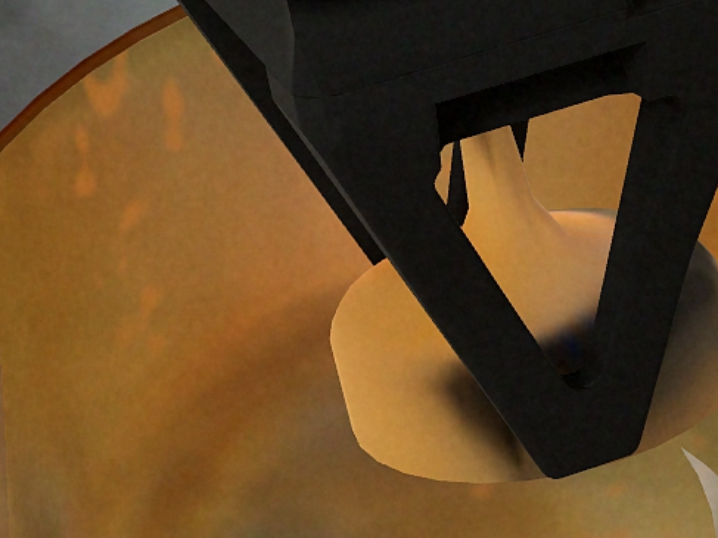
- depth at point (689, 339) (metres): 0.425
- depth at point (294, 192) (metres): 0.565
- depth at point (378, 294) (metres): 0.443
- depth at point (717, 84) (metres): 0.384
